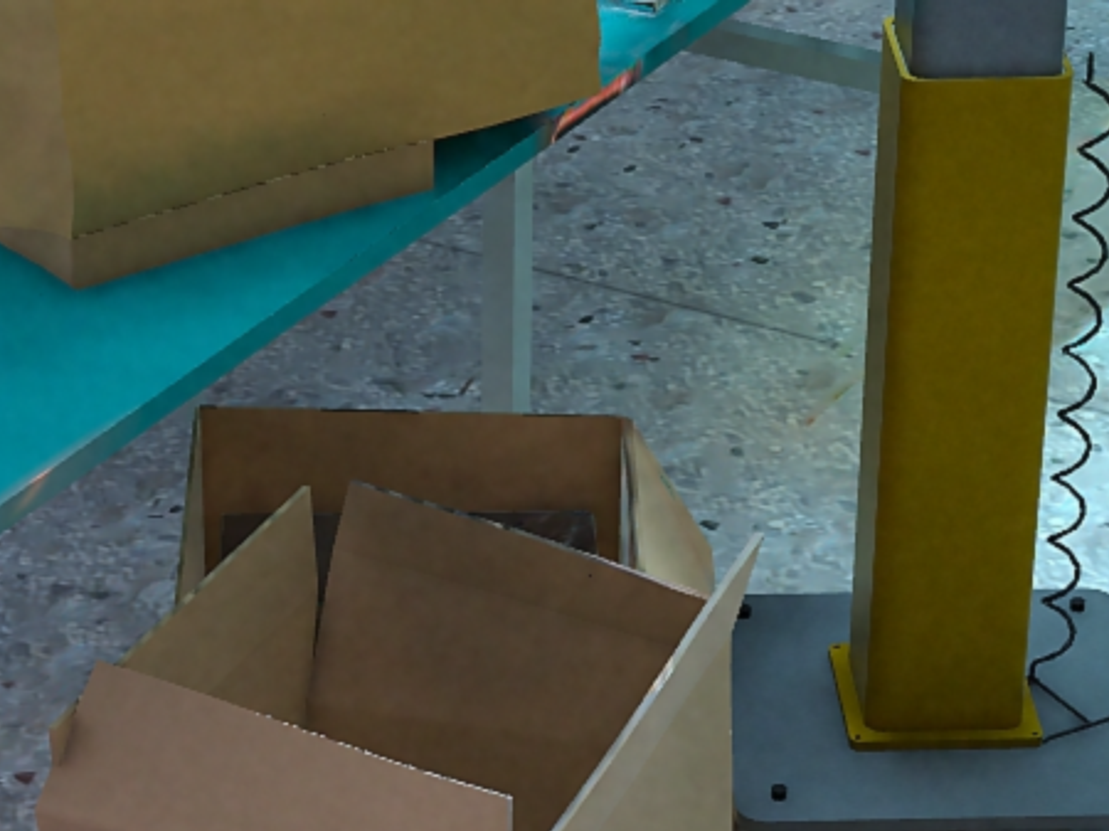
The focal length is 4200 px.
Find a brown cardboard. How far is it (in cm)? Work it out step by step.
Pixel: (112, 262)
Edges: (22, 254), (433, 184)
Size in the image = √((433 − 22)² + (254 − 184)²) = 417 px
Real size ≈ 38.4 cm
Distance = focal length × real size / size in the image = 4200 × 38.4 / 417 = 386.8 cm
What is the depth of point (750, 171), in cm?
552.9
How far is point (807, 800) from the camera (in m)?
4.150
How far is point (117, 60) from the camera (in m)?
3.503
